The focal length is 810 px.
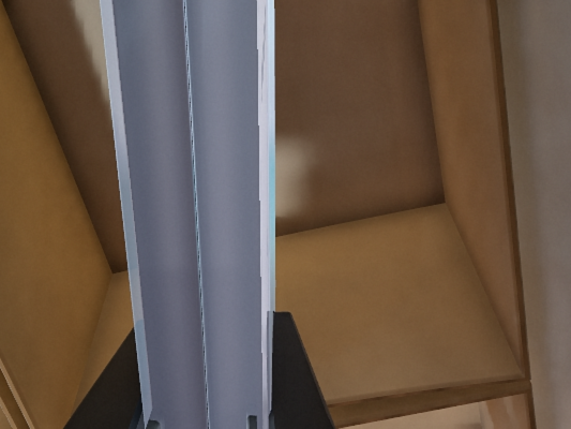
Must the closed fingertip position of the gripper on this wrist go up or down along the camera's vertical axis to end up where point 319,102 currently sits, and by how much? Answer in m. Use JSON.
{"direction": "up", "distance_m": 0.051}

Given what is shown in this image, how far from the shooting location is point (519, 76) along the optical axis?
14.5 centimetres

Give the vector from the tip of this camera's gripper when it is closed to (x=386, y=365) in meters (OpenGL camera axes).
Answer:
(0.031, -0.013, -0.069)

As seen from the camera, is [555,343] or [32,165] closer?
[555,343]

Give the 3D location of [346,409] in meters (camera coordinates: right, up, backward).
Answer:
(0.014, -0.044, -0.183)

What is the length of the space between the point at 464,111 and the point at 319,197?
70mm

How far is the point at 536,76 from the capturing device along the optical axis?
0.133 metres

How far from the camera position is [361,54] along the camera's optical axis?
218 millimetres

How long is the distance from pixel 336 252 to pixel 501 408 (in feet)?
0.199

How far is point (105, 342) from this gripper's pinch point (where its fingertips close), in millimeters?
113

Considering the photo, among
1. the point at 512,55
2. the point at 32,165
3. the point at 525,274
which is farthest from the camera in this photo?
the point at 32,165

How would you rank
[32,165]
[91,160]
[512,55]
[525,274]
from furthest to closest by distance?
1. [91,160]
2. [32,165]
3. [525,274]
4. [512,55]

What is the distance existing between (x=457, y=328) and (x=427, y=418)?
10.2 cm

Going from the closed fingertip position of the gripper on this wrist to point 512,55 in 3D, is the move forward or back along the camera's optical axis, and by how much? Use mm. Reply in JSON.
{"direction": "forward", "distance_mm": 32}

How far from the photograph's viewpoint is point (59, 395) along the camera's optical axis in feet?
0.633

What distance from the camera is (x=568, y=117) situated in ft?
0.393

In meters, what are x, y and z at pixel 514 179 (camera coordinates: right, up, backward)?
(0.047, 0.007, -0.168)

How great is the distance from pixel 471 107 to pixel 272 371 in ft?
0.301

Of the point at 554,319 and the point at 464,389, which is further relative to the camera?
the point at 464,389

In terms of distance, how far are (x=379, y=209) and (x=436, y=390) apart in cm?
7.7

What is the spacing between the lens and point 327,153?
232mm

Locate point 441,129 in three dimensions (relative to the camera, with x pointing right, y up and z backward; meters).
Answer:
(0.042, 0.023, -0.216)

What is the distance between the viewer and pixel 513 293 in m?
0.165

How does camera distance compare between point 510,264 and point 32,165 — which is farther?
point 32,165

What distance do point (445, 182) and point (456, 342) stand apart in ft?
0.197

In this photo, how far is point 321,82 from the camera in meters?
0.221

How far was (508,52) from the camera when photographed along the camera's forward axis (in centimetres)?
14.9
